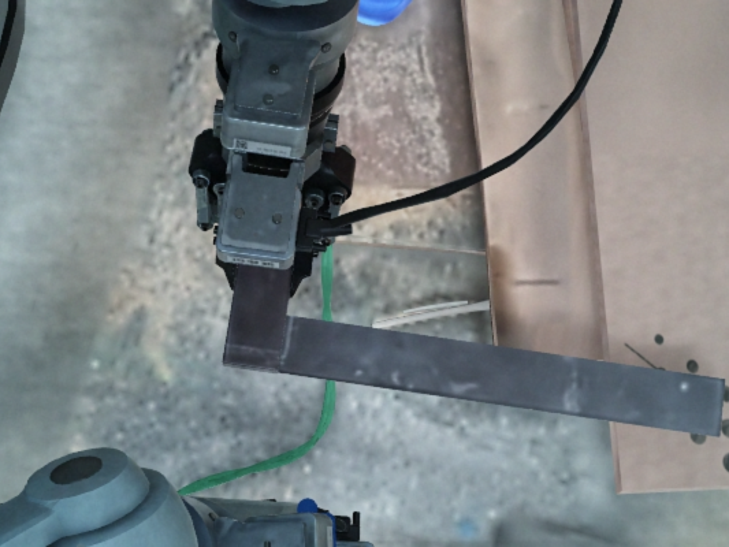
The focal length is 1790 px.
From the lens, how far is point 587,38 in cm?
120.7

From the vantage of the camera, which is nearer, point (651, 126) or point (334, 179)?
point (334, 179)

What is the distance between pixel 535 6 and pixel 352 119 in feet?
0.49

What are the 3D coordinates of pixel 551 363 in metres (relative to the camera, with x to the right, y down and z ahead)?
(0.114, 0.055, 1.091)

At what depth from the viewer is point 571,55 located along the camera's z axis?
4.066ft

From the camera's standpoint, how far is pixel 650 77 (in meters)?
1.20

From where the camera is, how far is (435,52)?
126.4 cm

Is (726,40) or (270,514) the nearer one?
(270,514)

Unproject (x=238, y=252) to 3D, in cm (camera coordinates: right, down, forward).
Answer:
(-6.7, -1.1, 94.8)

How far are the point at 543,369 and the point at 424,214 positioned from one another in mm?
188

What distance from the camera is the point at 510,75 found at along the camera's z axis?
1229mm

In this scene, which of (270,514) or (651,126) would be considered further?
(651,126)

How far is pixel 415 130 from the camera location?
4.098ft

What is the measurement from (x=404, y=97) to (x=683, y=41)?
0.642ft

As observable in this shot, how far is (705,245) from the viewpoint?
117.7cm

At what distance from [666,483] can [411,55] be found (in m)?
0.35

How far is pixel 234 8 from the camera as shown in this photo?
0.89 m
